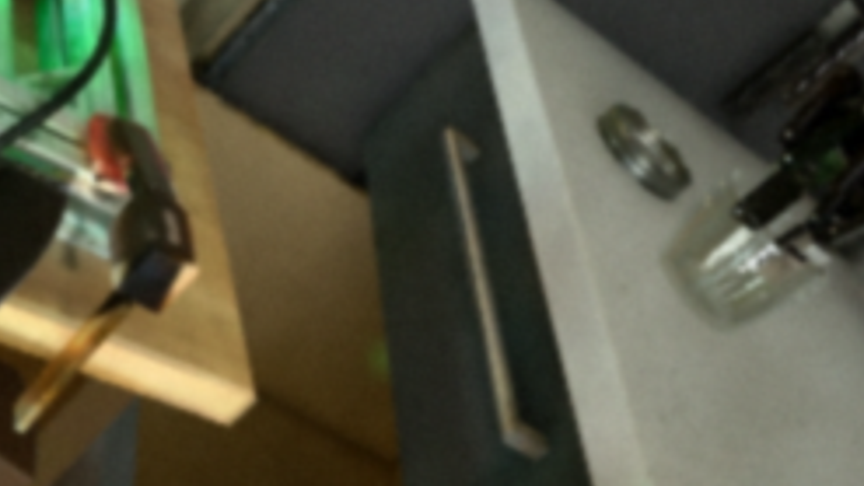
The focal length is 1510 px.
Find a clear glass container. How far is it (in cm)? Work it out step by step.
Pixel: (715, 270)
Endpoints: (696, 200), (777, 314)
Size in the image = √((777 - 696)² + (314 - 200)²) = 140 px
Actual size ≈ 7.9 cm
Distance = focal length × actual size / size in the image = 1510 × 7.9 / 140 = 85.2 cm
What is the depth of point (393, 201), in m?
1.258
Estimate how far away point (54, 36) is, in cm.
72.5
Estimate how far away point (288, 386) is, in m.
1.526
